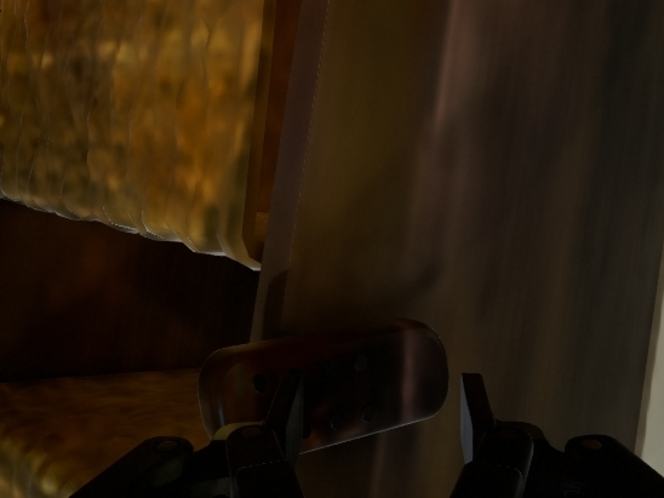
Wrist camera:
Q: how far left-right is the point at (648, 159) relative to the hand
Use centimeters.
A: 17.1 cm to the right, approximately.
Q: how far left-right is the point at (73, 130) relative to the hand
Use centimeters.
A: 17.7 cm to the left, approximately.
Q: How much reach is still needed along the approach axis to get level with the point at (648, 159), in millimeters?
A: Roughly 239 mm ahead of the tips.
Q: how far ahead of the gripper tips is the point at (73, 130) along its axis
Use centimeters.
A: About 19.0 cm, forward only.
